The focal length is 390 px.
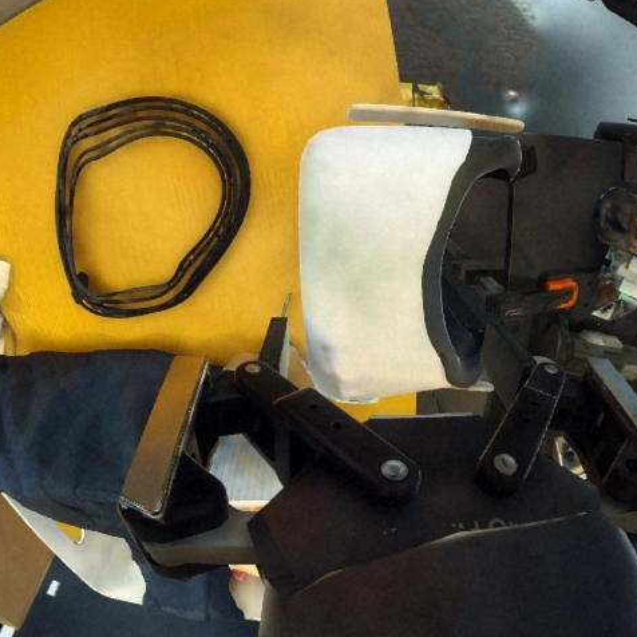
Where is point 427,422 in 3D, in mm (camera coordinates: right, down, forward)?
(29, 28, 99)

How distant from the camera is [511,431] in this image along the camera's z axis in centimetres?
8.4

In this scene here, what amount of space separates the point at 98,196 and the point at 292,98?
21.3 cm

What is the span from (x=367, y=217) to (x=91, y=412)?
1.087 ft

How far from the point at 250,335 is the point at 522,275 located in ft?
0.948

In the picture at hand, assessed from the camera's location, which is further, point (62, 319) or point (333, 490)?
point (62, 319)

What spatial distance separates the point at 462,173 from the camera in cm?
17.9

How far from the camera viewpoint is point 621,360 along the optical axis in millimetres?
346

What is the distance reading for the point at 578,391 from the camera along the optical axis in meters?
0.112

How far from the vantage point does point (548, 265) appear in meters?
0.352

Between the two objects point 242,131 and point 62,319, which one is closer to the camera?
point 242,131

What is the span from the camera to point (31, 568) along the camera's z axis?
50.6 centimetres

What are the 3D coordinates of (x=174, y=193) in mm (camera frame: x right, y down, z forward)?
(-134, -117, 330)

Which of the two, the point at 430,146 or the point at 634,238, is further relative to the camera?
the point at 634,238

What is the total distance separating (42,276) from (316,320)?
0.362 meters

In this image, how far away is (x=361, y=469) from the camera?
7.6cm

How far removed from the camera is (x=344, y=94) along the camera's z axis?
0.290 m
